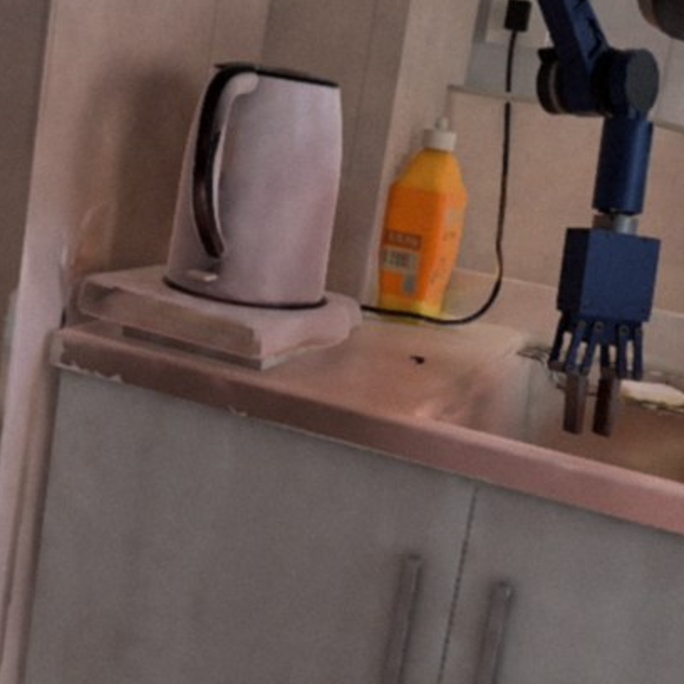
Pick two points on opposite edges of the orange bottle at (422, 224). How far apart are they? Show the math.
Real span ~ 20.7 cm
Endpoints: (408, 311), (435, 147)
Span in the image = sqrt((435 - 408)**2 + (311 - 147)**2) = 166 px
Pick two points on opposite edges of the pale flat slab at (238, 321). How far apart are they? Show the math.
Real span ~ 25.9 cm
Endpoints: (80, 294), (343, 339)
Span in the image = sqrt((343 - 80)**2 + (339 - 294)**2) = 267 px
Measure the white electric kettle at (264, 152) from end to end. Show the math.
Real span ~ 22.3 cm
Endpoints: (241, 301), (278, 67)
Span in the image = sqrt((278 - 241)**2 + (301 - 67)**2) = 237 px
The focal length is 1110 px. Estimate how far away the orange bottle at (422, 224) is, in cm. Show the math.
Depth = focal length * real span / span in the image = 1110 * 20.7 / 166 = 138.4 cm
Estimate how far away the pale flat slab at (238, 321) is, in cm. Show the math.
Depth = focal length * real span / span in the image = 1110 * 25.9 / 267 = 107.7 cm
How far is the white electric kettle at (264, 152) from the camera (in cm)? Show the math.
Depth = focal length * real span / span in the image = 1110 * 22.3 / 237 = 104.4 cm
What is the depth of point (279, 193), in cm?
104.4
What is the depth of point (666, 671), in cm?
89.1
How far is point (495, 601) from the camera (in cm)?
92.2
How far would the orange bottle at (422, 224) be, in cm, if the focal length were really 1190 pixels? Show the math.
Depth = focal length * real span / span in the image = 1190 * 20.7 / 166 = 148.4 cm
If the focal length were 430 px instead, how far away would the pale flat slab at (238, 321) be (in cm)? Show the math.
Depth = focal length * real span / span in the image = 430 * 25.9 / 267 = 41.7 cm
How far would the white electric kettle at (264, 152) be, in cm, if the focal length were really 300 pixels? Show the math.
Depth = focal length * real span / span in the image = 300 * 22.3 / 237 = 28.2 cm
